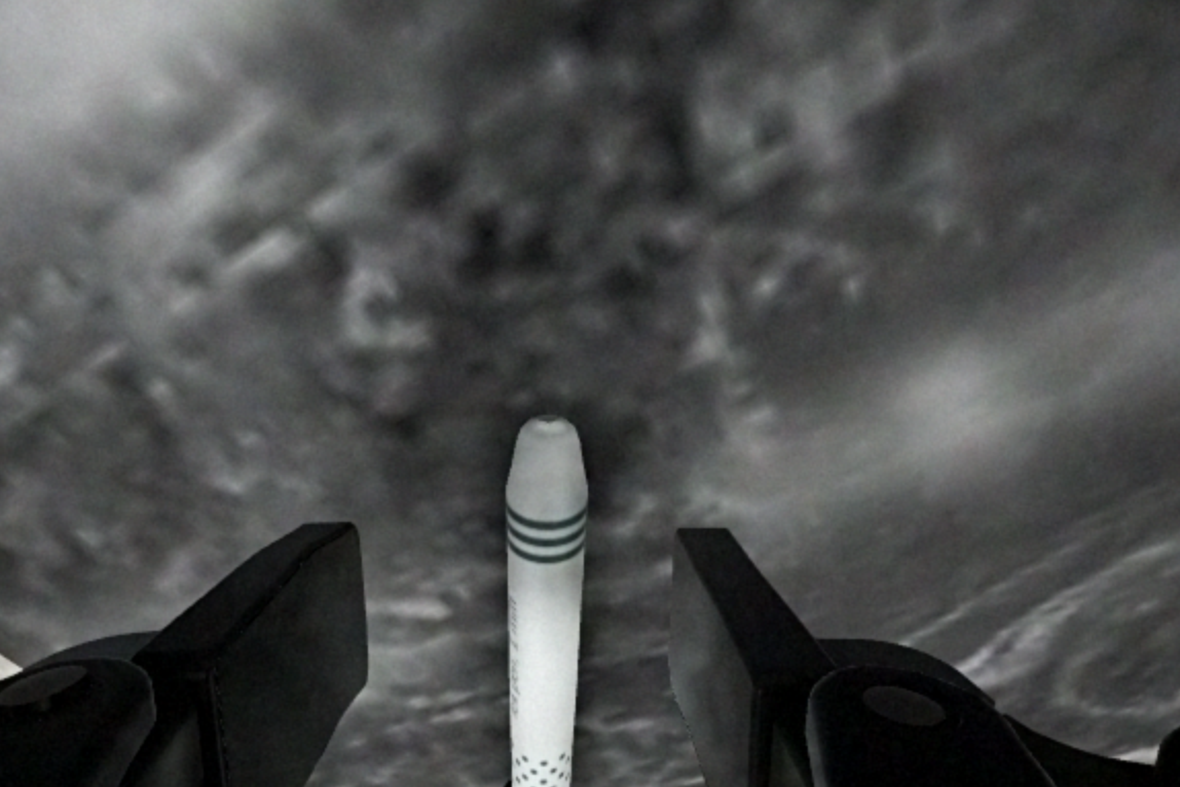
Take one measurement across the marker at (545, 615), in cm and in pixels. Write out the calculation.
True size ~ 1.1 cm
Opposite edges: (509, 615), (579, 615)
Apparent size = 579 - 509 = 70 px
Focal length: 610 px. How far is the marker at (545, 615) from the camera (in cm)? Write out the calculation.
Distance = focal length * true size / apparent size = 610 * 1.1 / 70 = 9.6 cm
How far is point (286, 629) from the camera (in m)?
0.06
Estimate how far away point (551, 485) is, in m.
0.08
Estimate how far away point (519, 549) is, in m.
0.09
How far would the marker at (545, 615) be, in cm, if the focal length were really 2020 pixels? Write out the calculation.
Distance = focal length * true size / apparent size = 2020 * 1.1 / 70 = 31.7 cm
